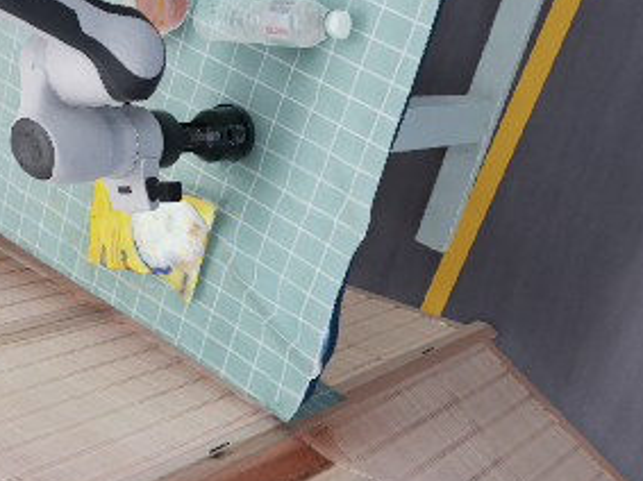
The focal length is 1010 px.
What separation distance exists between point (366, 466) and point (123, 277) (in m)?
0.484

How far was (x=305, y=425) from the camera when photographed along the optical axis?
152.2 cm

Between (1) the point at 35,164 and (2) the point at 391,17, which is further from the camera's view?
(2) the point at 391,17

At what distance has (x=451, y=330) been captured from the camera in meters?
2.037

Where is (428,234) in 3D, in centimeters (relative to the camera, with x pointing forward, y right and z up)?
(211.9, 22.2, 1.0)

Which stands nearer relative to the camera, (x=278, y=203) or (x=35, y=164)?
(x=35, y=164)

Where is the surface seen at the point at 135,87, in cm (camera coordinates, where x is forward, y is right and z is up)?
(110.9, -20.3, 16.5)

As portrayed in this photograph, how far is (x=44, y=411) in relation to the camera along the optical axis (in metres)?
1.406

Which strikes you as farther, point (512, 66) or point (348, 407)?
point (512, 66)

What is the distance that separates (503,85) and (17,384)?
3.554 ft

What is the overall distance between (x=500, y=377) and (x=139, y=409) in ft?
2.622

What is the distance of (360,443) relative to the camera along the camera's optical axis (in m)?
1.570

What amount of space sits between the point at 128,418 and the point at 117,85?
54.2cm

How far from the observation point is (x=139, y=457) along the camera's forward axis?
4.352 ft

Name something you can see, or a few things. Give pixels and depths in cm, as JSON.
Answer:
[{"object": "clear water bottle", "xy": [262, 28], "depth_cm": 131.2}]

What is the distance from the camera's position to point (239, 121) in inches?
54.86

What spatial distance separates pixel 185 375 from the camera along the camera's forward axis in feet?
5.282

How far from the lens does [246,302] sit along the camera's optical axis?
145.4cm
